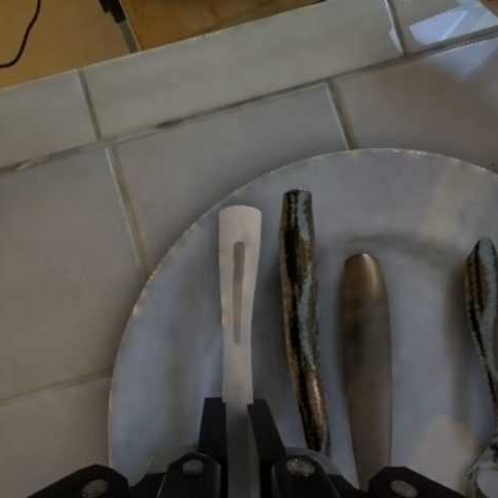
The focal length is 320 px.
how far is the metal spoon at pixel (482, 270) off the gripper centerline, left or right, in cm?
right 10

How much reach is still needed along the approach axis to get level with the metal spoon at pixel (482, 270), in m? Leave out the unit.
0.02

